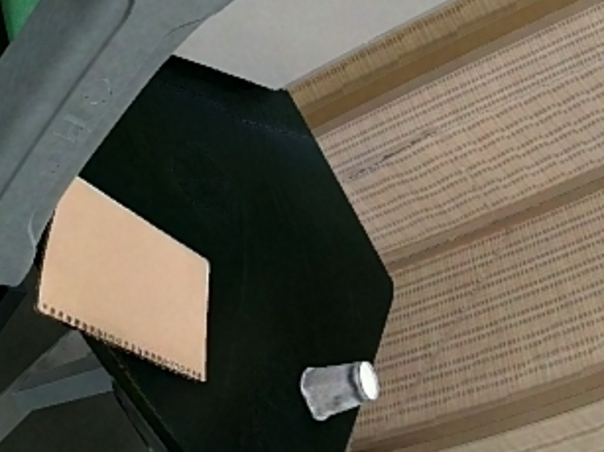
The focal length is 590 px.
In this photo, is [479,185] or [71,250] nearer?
[71,250]

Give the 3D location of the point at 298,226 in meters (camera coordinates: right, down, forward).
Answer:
(-0.006, 0.002, 0.917)

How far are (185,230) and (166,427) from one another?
0.23 meters

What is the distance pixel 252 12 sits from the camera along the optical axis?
67.7 cm

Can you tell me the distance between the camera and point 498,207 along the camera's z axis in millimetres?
1405

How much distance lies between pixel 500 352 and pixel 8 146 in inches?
46.43

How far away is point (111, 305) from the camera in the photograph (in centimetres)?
51.7

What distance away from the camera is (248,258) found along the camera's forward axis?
2.504 feet

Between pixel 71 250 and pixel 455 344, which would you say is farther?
pixel 455 344

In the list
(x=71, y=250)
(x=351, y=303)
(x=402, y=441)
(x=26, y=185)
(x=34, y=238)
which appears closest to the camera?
(x=26, y=185)

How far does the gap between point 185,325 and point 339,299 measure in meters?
0.40

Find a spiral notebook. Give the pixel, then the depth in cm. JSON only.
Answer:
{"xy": [99, 278], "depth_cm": 51.7}

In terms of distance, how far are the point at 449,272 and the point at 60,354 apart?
95.0 cm

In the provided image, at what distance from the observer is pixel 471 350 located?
1.26 m

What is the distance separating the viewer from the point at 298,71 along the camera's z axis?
89.7cm

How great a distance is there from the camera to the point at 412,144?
4.805 ft

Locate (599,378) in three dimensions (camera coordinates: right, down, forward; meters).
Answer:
(0.590, 0.303, 1.049)

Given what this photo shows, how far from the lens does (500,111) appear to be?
136.2 centimetres
